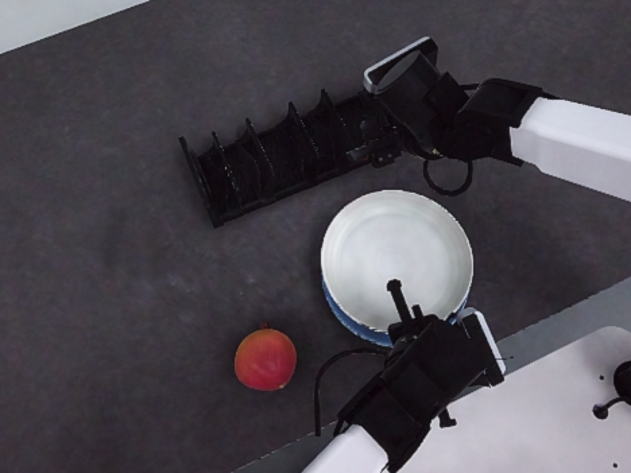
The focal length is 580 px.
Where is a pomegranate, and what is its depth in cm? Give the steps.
Position in the image: (264, 347)
Edges: (242, 383), (288, 338)
Size in the image = √((288 − 242)² + (383 − 338)²) = 64 px
True size ≈ 7.9 cm
Distance from the camera = focal length × true size / size in the image = 580 × 7.9 / 64 = 71.6 cm
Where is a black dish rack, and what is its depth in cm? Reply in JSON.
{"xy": [266, 175], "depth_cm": 88.7}
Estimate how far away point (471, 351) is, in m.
0.530
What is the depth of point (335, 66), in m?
0.977
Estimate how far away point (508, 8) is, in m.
1.016
